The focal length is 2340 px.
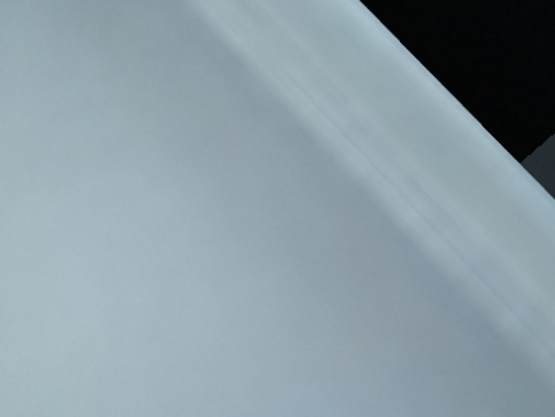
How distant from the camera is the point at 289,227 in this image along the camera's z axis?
35.4 cm

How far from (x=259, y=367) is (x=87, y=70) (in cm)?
5.7

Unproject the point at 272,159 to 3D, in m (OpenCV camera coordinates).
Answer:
(-0.001, -0.008, 0.359)

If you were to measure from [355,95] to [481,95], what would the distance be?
0.191 metres

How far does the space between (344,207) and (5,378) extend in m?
0.057

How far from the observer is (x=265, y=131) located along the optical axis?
0.361m

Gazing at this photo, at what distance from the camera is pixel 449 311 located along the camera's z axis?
0.347m

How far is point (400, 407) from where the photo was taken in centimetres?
34.2

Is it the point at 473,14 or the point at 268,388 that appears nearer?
the point at 268,388

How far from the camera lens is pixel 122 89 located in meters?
0.365

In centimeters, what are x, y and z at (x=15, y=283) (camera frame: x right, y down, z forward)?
(-4.0, 1.1, 35.3)

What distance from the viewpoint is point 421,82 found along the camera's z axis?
35.8 centimetres

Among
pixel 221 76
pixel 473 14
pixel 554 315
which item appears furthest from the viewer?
pixel 473 14

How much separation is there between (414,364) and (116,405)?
1.75 inches

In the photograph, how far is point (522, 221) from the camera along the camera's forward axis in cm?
34.8

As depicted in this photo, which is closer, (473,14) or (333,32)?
(333,32)

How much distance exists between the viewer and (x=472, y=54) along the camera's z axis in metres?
0.550

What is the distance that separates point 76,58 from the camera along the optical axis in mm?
367

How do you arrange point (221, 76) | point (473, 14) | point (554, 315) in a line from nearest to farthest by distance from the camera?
1. point (554, 315)
2. point (221, 76)
3. point (473, 14)

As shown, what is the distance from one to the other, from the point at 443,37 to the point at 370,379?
8.65 inches

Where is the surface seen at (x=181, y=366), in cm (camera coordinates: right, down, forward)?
(-1.4, 2.3, 34.6)

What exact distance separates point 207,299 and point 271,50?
1.64 inches
